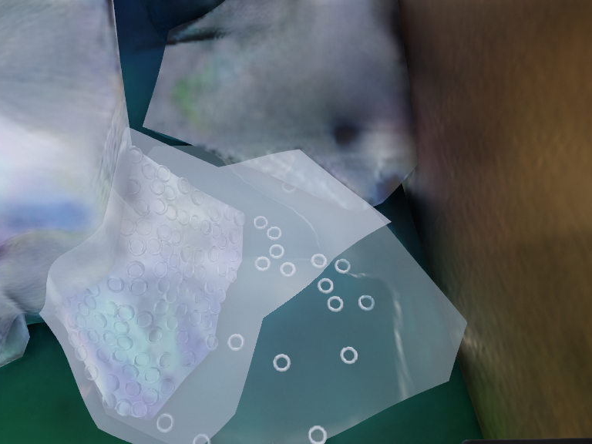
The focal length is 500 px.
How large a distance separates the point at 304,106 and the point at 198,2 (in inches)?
3.91

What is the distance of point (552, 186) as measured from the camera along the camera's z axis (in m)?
0.16

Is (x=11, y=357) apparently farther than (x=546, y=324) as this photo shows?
Yes

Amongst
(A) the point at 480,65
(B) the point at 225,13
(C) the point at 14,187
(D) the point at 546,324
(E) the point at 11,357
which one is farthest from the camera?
(B) the point at 225,13

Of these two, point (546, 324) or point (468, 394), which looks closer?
point (546, 324)

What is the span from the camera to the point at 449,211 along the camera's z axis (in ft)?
0.76

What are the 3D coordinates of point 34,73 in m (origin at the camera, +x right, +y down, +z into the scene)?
(-0.083, -0.047, 0.154)

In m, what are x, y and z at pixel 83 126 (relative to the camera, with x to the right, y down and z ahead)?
(-0.067, -0.030, 0.155)

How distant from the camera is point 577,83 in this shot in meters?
0.14

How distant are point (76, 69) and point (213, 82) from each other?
0.11m

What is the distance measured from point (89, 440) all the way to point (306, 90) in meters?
0.20

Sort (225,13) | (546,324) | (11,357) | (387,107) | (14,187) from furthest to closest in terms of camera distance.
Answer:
(225,13) → (387,107) → (11,357) → (546,324) → (14,187)

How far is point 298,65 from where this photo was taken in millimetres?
259

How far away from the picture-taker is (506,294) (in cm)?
19.1

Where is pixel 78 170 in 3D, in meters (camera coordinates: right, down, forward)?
(-0.066, -0.016, 0.148)

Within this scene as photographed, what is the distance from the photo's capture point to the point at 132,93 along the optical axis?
314 millimetres

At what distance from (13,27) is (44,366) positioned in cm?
15.1

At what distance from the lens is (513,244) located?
0.600ft

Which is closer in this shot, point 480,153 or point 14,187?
point 14,187

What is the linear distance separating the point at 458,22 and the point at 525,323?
0.400 feet

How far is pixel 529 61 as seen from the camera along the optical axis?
16.6 centimetres

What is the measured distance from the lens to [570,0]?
0.477 feet

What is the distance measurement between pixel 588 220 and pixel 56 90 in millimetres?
162
